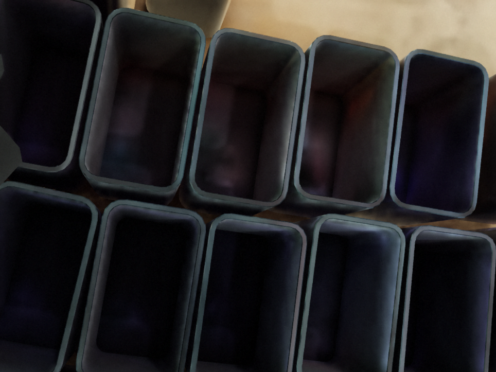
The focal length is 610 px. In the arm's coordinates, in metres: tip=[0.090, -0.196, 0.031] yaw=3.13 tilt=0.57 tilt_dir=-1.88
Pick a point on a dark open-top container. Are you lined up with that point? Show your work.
Dark open-top container: pixel (141, 96)
Where the gripper would land: (209, 162)
Error right in the picture ≈ -0.026 m
Error up in the picture ≈ 0.025 m
Picture right, in the arm's axes = (cos(yaw), sin(yaw)) = (cos(3.13), sin(3.13)) = (-1.000, 0.012)
Picture up, in the arm's axes = (-sin(yaw), cos(yaw)) = (-0.012, -1.000)
Move = error right × picture right + error up × picture up = -0.026 × (-1.000, 0.012) + 0.025 × (-0.012, -1.000) = (0.026, -0.025) m
New position = tip + move = (0.090, -0.196) + (0.026, -0.025) = (0.116, -0.221) m
Length of the move = √(0.026² + (-0.025)²) = 0.036 m
Lined up (within 0.02 m)? 0.036 ≥ 0.02, so no
